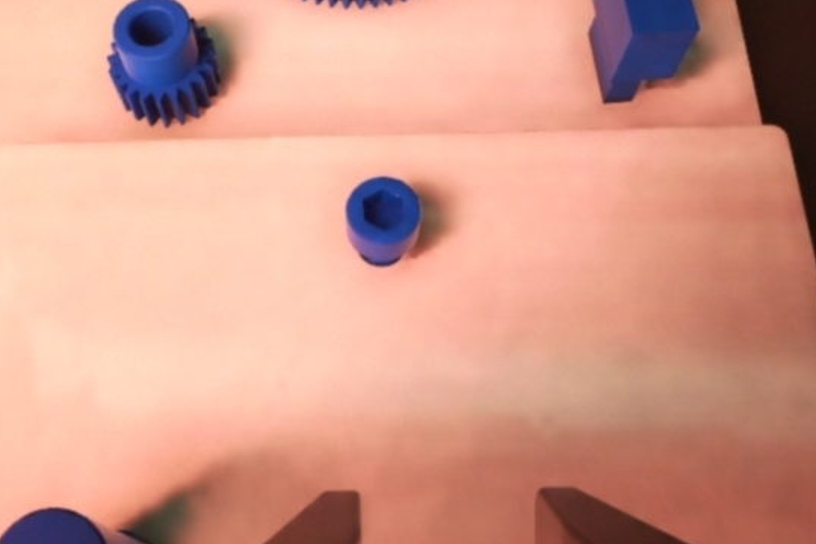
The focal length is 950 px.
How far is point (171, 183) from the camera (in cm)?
17.8
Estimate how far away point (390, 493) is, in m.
0.154
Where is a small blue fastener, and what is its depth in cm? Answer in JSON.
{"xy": [381, 241], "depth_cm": 15.6}
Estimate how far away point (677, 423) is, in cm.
15.6
